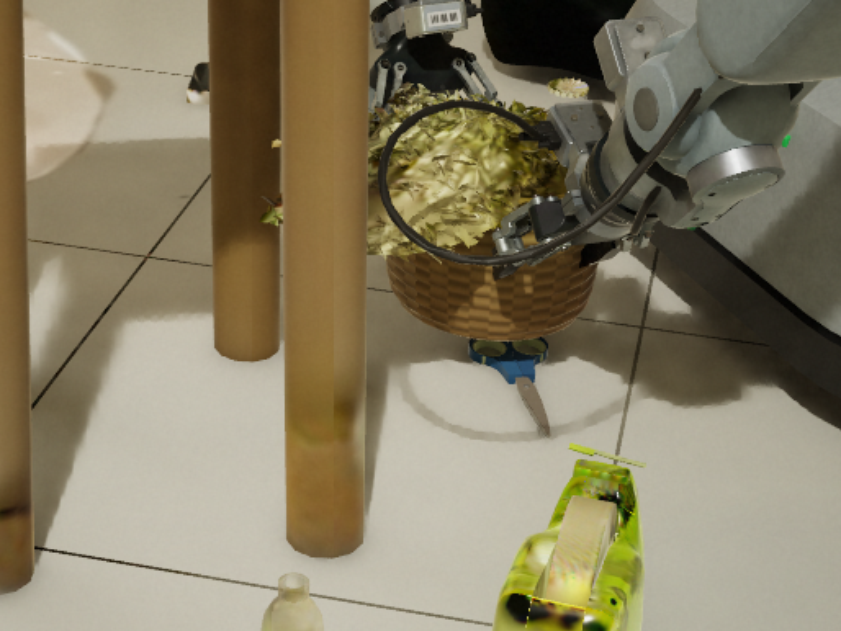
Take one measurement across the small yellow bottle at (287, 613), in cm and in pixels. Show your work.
Actual span ≈ 3.2 cm
Edge pixels: (265, 613), (320, 613)
Apparent span = 320 - 265 = 55 px
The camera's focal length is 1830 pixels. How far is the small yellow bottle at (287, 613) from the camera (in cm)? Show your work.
Depth = focal length × actual span / apparent span = 1830 × 3.2 / 55 = 106.5 cm
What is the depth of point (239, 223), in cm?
139.1
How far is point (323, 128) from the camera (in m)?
1.088
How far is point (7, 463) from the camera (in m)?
1.131
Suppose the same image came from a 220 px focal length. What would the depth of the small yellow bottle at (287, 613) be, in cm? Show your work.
Depth = focal length × actual span / apparent span = 220 × 3.2 / 55 = 12.8 cm
